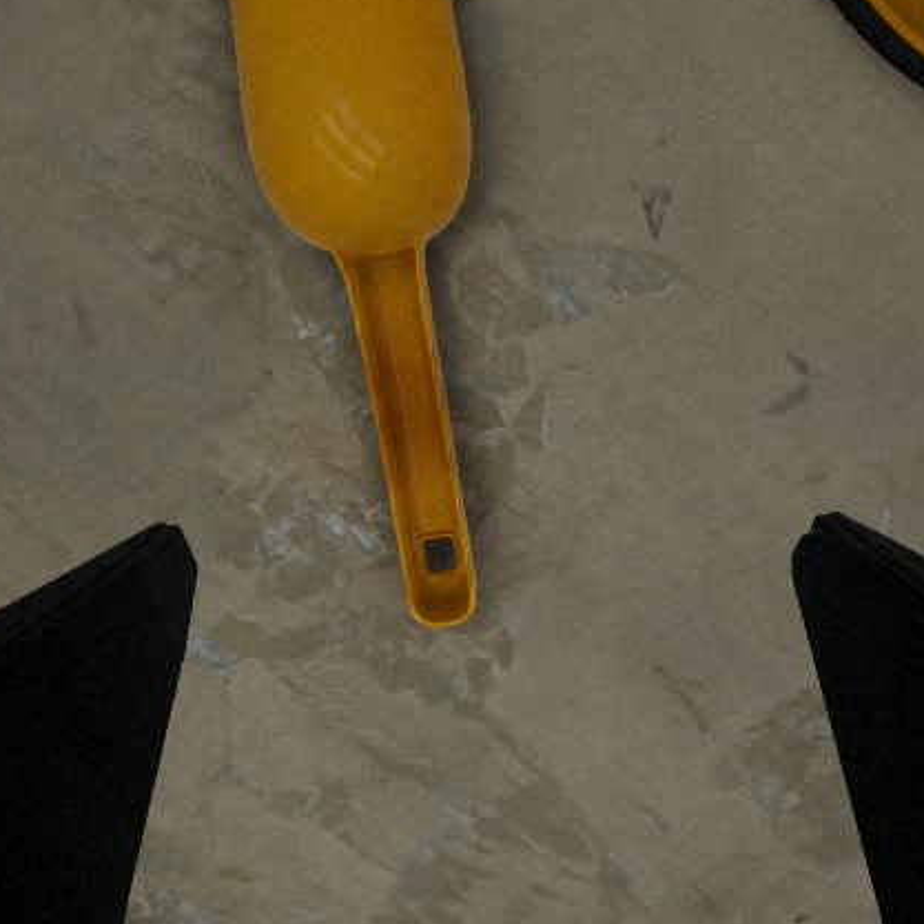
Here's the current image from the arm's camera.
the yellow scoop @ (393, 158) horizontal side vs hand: left
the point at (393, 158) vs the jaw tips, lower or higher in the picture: higher
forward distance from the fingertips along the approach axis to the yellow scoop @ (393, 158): 5.3 in
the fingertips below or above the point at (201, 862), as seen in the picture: above
